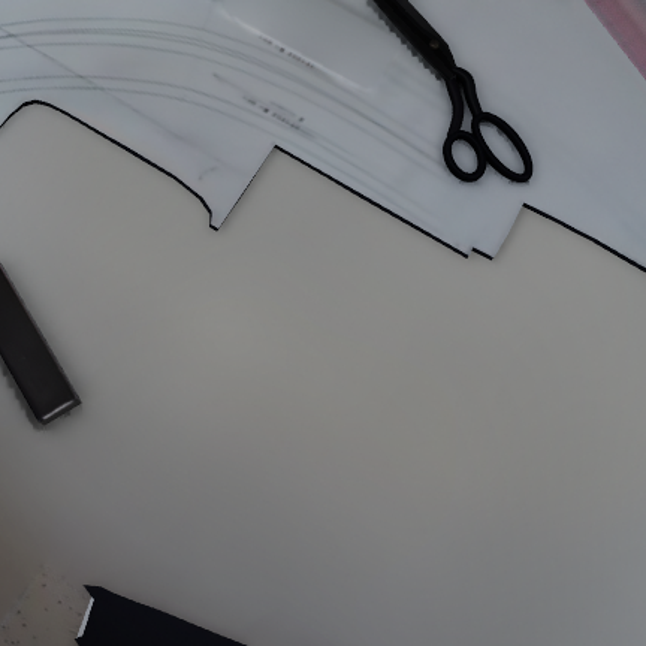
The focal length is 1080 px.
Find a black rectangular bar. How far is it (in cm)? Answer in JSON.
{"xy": [11, 332], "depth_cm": 99.0}
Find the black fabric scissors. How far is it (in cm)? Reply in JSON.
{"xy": [403, 21], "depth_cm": 103.9}
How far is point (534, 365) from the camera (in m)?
0.98
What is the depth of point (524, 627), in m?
0.93
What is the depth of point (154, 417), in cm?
98.7
